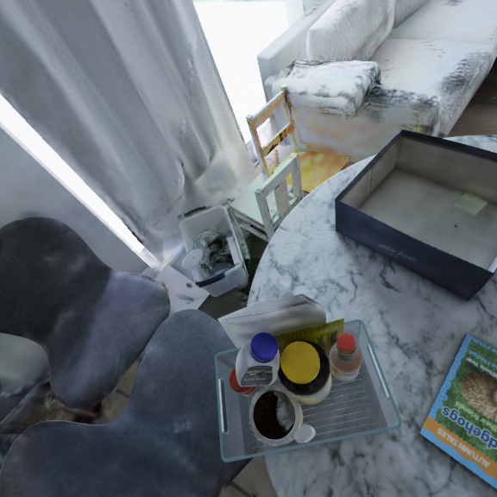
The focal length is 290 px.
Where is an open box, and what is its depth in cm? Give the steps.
Pixel: (474, 217)
Endpoints: (403, 267), (468, 145)
Span in pixels = √((468 − 403)² + (267 − 145)²) = 138 px
Physical span ≈ 30.7 cm
Depth = focal length × physical span / span in pixels = 290 × 30.7 / 138 = 64.5 cm
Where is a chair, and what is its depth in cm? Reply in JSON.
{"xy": [97, 345], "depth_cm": 100.8}
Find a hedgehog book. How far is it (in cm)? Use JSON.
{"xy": [481, 385], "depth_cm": 47.2}
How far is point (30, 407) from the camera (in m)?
1.388
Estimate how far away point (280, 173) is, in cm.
119.5
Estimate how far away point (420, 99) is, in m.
1.223
